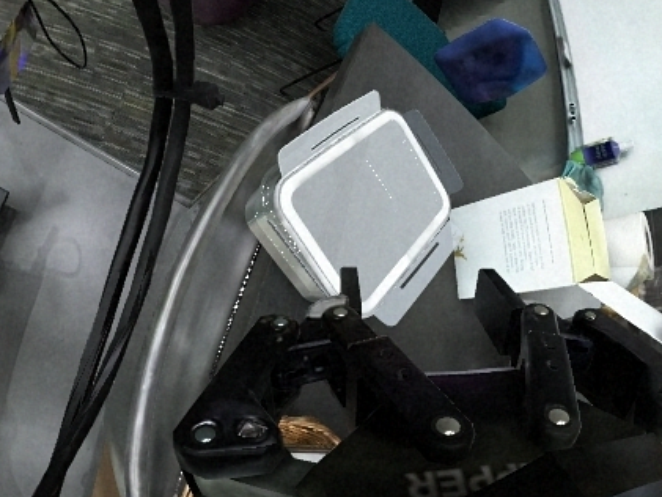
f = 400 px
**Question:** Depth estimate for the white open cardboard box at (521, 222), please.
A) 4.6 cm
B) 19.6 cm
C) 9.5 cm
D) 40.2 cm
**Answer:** D

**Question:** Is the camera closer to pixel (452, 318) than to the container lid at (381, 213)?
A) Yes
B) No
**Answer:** B

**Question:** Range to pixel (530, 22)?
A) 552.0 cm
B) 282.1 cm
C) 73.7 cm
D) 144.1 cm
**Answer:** D

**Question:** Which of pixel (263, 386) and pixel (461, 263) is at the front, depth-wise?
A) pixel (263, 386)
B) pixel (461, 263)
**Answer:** A

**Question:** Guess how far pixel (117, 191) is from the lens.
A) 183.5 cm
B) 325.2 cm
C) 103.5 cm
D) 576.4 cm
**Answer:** C

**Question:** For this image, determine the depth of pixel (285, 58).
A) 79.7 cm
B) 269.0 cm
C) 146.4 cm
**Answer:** C

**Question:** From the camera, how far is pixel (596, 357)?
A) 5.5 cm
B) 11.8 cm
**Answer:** B

